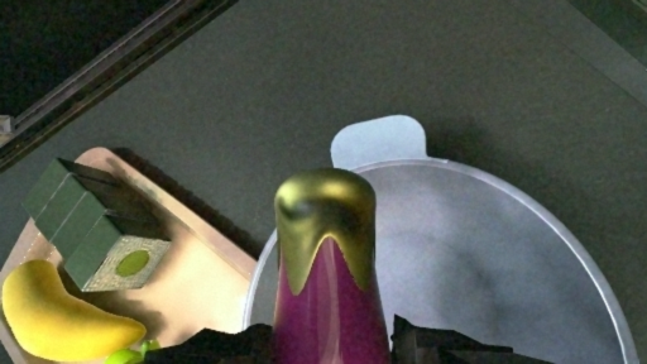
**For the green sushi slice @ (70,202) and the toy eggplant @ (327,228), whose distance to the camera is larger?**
the green sushi slice

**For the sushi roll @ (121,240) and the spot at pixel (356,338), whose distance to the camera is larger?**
the sushi roll @ (121,240)

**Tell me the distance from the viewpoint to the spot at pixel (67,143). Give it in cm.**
25.4 cm

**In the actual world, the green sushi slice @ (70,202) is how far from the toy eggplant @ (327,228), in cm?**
19.1 cm

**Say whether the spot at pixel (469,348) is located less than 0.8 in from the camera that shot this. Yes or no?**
no

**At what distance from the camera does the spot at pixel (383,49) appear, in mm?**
184 mm

